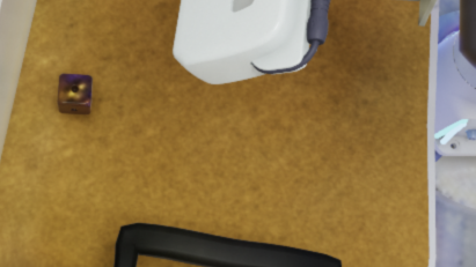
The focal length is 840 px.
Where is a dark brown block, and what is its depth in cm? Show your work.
Pixel: (77, 102)
Opposite edges: (73, 114), (76, 74)
Apparent size = √((76 - 73)² + (114 - 74)²) = 40 px
Physical size ≈ 4.6 cm
Depth = focal length · physical size / apparent size = 840 · 4.6 / 40 = 96.6 cm
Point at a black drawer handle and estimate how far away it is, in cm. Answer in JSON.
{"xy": [190, 242], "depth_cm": 77.1}
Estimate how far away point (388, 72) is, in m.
1.004
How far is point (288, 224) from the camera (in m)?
0.945
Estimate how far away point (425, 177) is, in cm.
97.4
